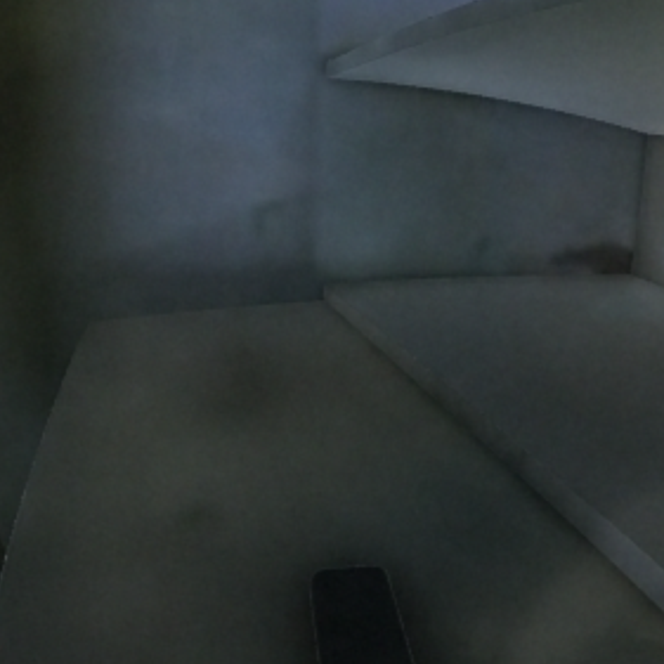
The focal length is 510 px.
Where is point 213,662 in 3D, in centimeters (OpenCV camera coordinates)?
(-3.3, 9.1, 11.9)

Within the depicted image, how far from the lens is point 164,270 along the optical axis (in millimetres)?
398

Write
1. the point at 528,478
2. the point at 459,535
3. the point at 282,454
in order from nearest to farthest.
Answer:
1. the point at 459,535
2. the point at 528,478
3. the point at 282,454

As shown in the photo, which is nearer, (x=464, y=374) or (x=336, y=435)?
(x=336, y=435)

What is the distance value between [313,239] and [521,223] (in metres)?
0.216

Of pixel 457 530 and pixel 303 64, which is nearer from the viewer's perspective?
pixel 457 530

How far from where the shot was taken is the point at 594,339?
332mm

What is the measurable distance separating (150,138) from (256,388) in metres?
0.220

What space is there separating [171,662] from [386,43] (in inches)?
12.60

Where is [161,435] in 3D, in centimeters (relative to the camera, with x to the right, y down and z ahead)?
(-8.1, 4.9, 23.2)

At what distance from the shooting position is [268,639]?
128 mm

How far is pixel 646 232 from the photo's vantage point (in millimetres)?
526

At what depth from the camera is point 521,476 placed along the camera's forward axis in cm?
20.4

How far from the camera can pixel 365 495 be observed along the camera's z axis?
0.640ft

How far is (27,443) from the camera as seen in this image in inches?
15.93

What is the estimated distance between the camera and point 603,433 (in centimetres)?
21.2

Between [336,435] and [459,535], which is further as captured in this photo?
[336,435]

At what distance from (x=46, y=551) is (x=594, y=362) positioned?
0.306m

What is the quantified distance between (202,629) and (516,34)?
263 millimetres

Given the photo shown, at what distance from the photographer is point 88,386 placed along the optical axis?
278mm

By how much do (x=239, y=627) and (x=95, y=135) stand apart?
1.163 feet

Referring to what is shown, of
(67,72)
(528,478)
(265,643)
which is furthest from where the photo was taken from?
(67,72)

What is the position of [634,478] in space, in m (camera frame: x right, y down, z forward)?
(0.123, 0.058, 0.178)
